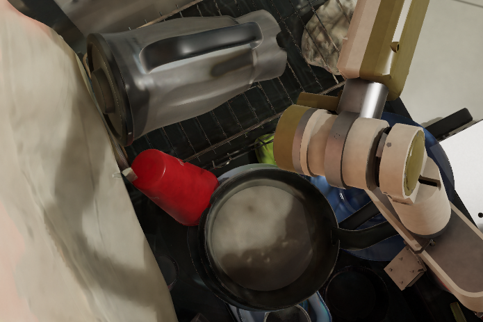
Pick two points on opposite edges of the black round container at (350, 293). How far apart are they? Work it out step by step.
Actual size ~ 11.2 cm
Opposite edges: (323, 293), (388, 293)
Size in pixels = 388 - 323 = 65 px
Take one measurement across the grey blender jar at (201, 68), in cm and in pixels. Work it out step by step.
Actual size ~ 13.6 cm
Opposite edges: (186, 17), (214, 108)
Size in pixels = sqrt((214 - 186)**2 + (108 - 17)**2) = 95 px
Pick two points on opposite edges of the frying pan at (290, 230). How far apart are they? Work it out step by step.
Actual size ~ 19.4 cm
Opposite edges: (249, 172), (325, 281)
Size in pixels = sqrt((325 - 249)**2 + (281 - 172)**2) = 133 px
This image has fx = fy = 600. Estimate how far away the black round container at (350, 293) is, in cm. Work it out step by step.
Depth = focal length * actual size / size in pixels = 600 * 11.2 / 65 = 103.4 cm
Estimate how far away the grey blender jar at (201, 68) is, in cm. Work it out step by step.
Depth = focal length * actual size / size in pixels = 600 * 13.6 / 95 = 85.9 cm
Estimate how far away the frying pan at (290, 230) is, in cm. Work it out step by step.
Depth = focal length * actual size / size in pixels = 600 * 19.4 / 133 = 87.5 cm
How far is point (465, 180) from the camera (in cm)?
144.0
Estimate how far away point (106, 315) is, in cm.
65.6
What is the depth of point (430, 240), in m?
0.502
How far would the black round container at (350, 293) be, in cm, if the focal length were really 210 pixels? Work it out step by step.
Depth = focal length * actual size / size in pixels = 210 * 11.2 / 65 = 36.2 cm
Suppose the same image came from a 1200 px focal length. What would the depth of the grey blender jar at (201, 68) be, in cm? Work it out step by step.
Depth = focal length * actual size / size in pixels = 1200 * 13.6 / 95 = 171.8 cm
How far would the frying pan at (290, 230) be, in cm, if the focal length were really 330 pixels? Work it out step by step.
Depth = focal length * actual size / size in pixels = 330 * 19.4 / 133 = 48.1 cm
